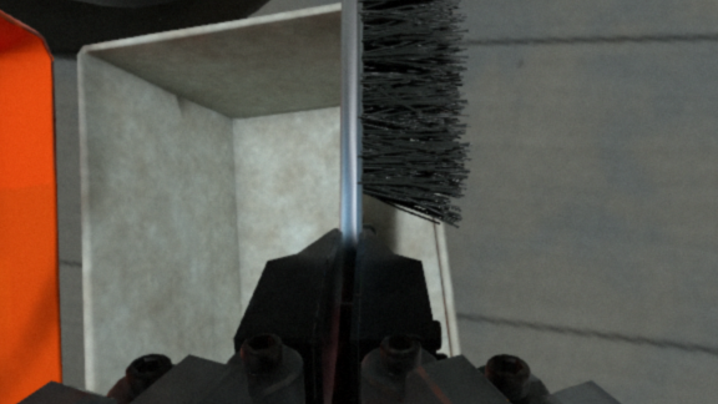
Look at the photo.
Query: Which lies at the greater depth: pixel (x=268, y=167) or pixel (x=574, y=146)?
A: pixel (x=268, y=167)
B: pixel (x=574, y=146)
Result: A
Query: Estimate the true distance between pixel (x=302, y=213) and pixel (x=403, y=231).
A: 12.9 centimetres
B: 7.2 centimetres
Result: B
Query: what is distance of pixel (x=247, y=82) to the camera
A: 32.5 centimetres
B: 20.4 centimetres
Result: A
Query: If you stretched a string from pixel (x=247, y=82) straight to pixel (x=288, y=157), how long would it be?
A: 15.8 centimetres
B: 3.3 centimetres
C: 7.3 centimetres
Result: C
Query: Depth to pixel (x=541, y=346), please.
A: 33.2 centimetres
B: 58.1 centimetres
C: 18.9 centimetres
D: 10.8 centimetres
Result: A
